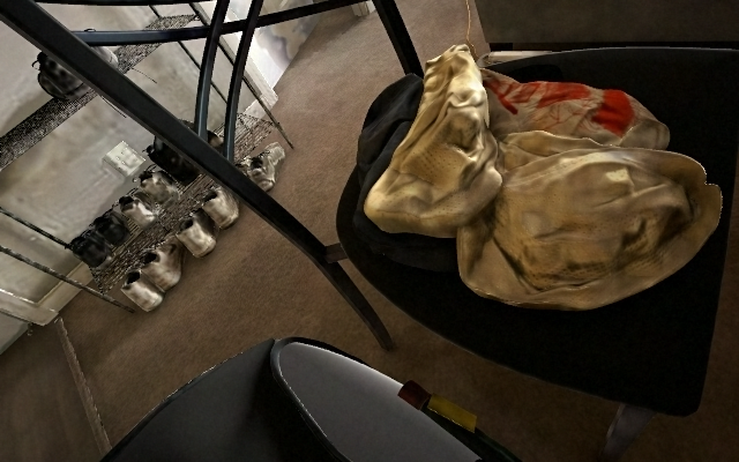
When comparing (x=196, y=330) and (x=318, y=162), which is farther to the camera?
(x=318, y=162)

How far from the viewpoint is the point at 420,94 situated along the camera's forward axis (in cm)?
44.5

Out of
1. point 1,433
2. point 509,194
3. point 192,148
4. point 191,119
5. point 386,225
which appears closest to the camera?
point 509,194

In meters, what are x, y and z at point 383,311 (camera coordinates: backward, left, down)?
(-0.937, -0.038, 0.212)

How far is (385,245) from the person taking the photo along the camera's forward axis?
0.37 m

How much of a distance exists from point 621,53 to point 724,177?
0.24 metres

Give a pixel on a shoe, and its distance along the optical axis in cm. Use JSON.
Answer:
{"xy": [271, 156], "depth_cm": 147.8}

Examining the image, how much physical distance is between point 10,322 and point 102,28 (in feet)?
4.07

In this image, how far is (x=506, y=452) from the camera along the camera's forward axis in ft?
1.15

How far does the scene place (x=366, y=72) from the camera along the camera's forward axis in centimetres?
172.5

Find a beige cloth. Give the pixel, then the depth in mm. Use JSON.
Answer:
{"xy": [561, 210], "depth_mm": 292}

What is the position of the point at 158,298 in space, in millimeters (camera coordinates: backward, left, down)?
(-1296, 768, 246)

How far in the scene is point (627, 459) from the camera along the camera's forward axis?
599 millimetres

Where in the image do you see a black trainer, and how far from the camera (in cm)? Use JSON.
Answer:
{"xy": [116, 226], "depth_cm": 136.9}

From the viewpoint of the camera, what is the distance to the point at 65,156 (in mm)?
1391

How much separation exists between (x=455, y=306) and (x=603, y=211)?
16.2cm

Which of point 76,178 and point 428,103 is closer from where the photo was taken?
point 428,103

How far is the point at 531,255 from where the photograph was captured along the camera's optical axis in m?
0.31

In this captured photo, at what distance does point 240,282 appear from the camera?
1.21 metres

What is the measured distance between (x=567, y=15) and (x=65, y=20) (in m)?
1.67
